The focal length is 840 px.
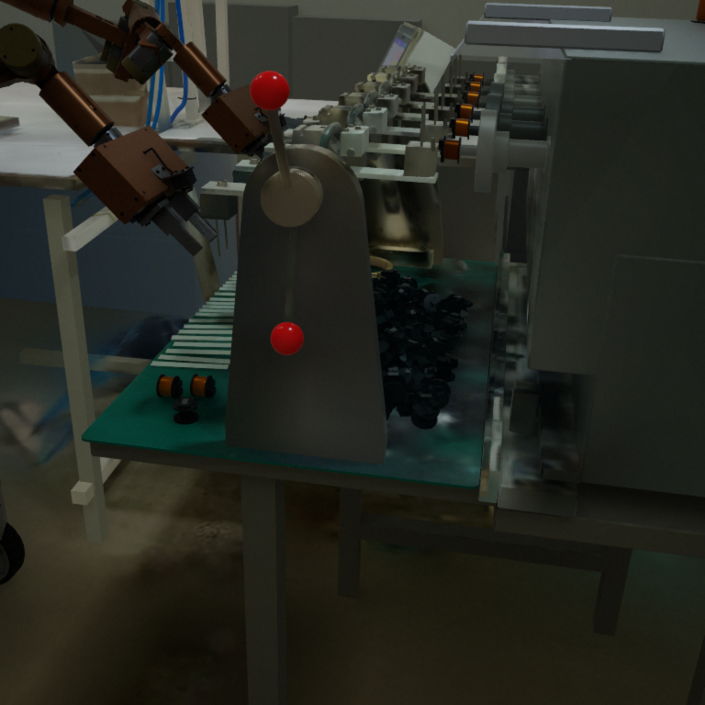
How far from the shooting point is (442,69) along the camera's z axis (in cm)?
147.1

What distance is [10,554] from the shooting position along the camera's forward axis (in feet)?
5.68

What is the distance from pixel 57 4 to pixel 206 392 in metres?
1.01

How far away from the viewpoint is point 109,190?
0.97m

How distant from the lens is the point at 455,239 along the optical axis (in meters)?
2.58

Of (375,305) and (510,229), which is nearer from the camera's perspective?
(375,305)

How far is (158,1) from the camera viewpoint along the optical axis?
5.652ft

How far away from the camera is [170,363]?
1.09m

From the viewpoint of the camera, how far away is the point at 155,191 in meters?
1.00

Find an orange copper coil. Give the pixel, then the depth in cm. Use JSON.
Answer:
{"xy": [162, 382], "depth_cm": 99.5}

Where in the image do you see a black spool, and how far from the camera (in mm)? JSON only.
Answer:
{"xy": [186, 411], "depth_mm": 944}

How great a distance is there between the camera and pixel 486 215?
2.53 metres

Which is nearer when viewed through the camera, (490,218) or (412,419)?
(412,419)

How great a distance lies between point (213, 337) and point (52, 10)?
858 mm

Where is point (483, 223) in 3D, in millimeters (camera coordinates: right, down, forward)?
(397, -392, 2545)

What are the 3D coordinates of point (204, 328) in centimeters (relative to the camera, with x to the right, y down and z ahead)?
(-21.2, -3.5, 119.9)

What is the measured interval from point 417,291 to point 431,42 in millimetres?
469

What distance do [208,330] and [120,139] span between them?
0.30 m

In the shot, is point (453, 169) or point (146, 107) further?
point (453, 169)
